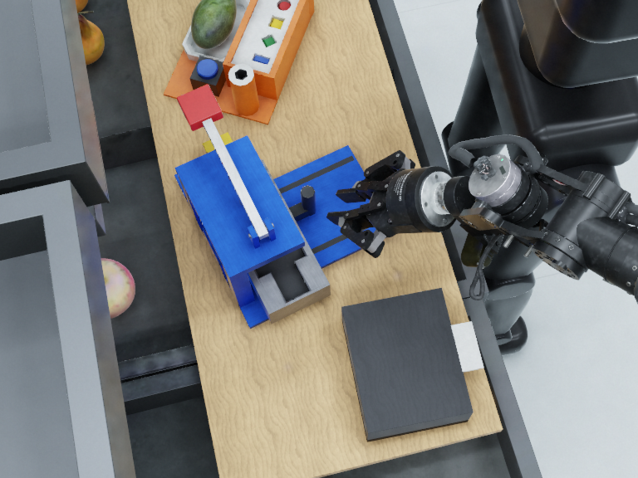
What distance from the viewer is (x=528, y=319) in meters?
2.123

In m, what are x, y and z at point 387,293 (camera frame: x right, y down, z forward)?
(0.090, 0.072, 1.222)

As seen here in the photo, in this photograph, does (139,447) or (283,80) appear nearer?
(139,447)

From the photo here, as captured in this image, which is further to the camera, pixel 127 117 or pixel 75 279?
pixel 127 117

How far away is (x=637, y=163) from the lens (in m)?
2.265

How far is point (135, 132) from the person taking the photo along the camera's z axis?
137.6 centimetres

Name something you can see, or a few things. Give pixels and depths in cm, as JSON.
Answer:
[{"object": "green fruit", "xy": [208, 26], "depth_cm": 131.9}, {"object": "case", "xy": [381, 335], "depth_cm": 113.8}, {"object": "blue stand", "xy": [246, 218], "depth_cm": 113.3}]

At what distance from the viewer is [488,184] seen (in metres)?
0.935

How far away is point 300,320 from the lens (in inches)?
47.70

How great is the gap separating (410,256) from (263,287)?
0.677 feet

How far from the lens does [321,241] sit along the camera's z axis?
1245 mm

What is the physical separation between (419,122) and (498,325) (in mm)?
689

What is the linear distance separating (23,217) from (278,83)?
0.656 meters

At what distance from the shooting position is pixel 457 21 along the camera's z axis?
2.438 metres

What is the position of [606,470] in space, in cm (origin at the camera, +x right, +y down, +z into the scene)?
(61.9, 50.1, 198.9)

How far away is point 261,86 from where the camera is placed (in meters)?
1.312

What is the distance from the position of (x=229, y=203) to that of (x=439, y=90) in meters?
1.330

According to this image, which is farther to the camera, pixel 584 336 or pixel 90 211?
pixel 584 336
